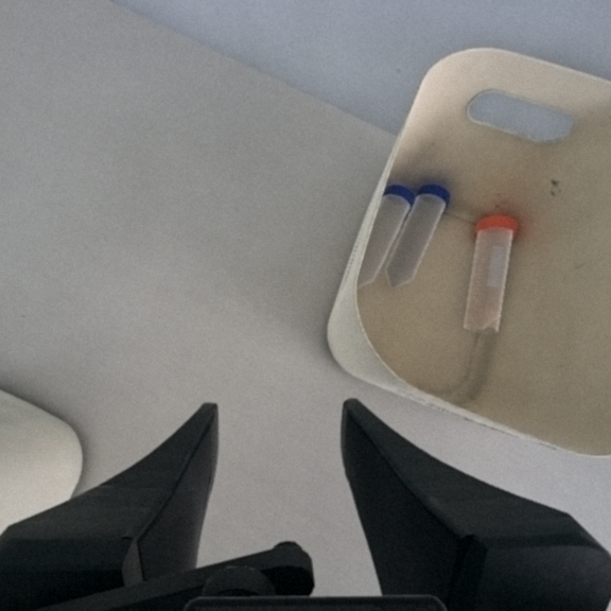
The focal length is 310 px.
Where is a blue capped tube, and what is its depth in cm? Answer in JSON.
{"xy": [425, 212], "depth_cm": 31.5}
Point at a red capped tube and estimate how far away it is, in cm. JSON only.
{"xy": [487, 262], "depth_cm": 30.7}
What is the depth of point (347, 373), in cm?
30.7
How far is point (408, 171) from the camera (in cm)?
32.6
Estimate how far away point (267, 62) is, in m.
0.383
